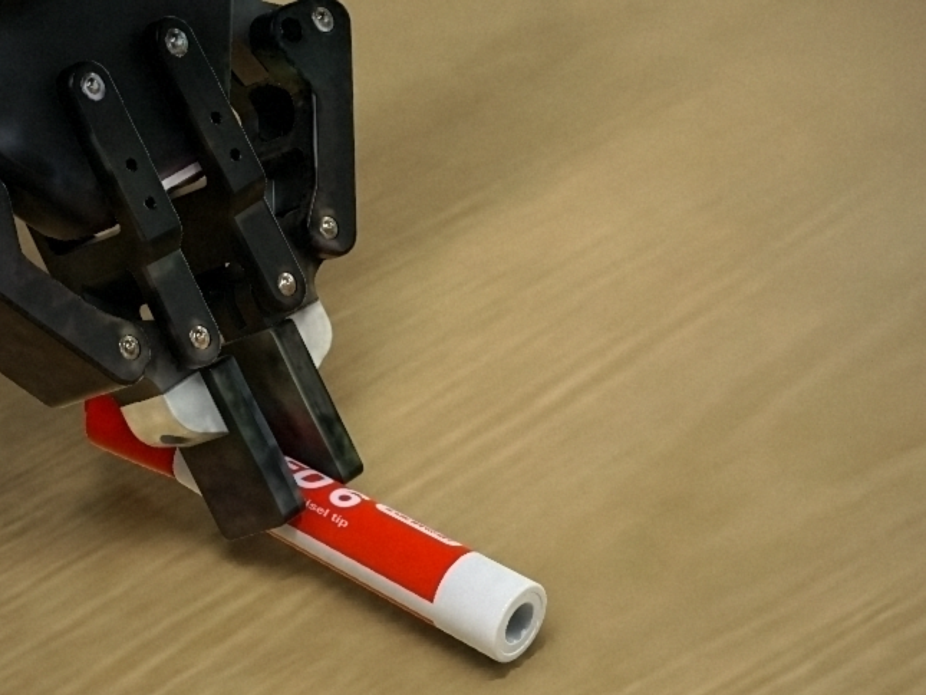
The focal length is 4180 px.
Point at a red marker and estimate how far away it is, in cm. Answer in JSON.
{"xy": [333, 513], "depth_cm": 89.0}
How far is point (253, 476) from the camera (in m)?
0.888
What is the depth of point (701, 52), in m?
1.096
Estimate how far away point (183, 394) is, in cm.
88.1
